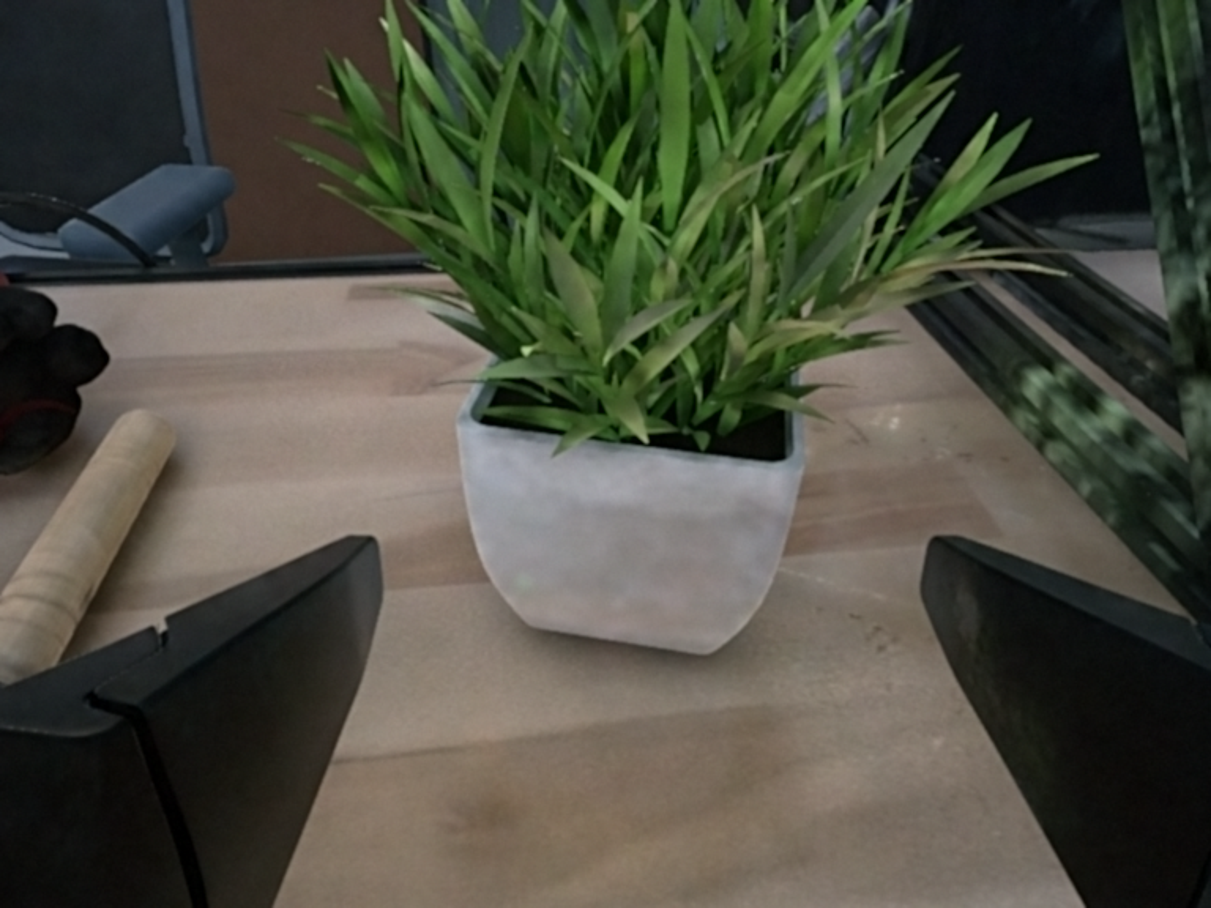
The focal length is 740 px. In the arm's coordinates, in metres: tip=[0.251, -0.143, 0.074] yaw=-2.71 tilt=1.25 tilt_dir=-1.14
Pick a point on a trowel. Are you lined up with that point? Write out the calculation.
Trowel: at (33, 596)
Where the gripper would land if lowered vertically: (633, 791)
Error right in the picture ≈ -0.136 m
Error up in the picture ≈ 0.037 m
Picture right, in the arm's axes = (cos(yaw), sin(yaw)) = (cos(-2.71), sin(-2.71)) = (-0.908, -0.418)
Picture up, in the arm's axes = (-sin(yaw), cos(yaw)) = (0.418, -0.908)
Move = error right · picture right + error up · picture up = -0.136 · (-0.908, -0.418) + 0.037 · (0.418, -0.908) = (0.139, 0.023) m
New position = tip + move = (0.251, -0.143) + (0.139, 0.023) = (0.390, -0.120) m
Length of the move = √(0.139² + 0.023²) = 0.141 m
Lined up (within 0.02 m)? 0.141 ≥ 0.02, so no
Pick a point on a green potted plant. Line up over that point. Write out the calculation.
Green potted plant: at (590, 448)
Where the gripper would land if lowered vertically: (633, 791)
Error right in the picture ≈ -0.009 m
Error up in the picture ≈ 0.030 m
Picture right, in the arm's axes = (cos(yaw), sin(yaw)) = (cos(-2.71), sin(-2.71)) = (-0.908, -0.418)
Picture up, in the arm's axes = (-sin(yaw), cos(yaw)) = (0.418, -0.908)
Move = error right · picture right + error up · picture up = -0.009 · (-0.908, -0.418) + 0.030 · (0.418, -0.908) = (0.021, -0.023) m
New position = tip + move = (0.251, -0.143) + (0.021, -0.023) = (0.272, -0.166) m
Length of the move = √(0.021² + (-0.023)²) = 0.031 m
Already lined up (within 0.02 m)? 0.031 ≥ 0.02, so no
